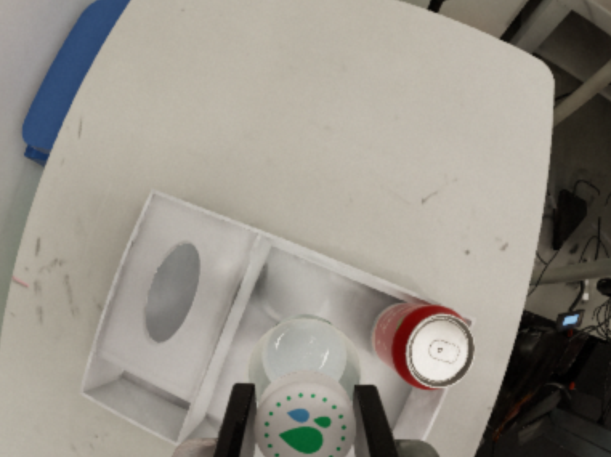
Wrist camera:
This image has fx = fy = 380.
the red drink can near 440,345 lateral offset relative to the gripper - Right by 97 mm.
depth of the red drink can near 440,345 - 256 mm.
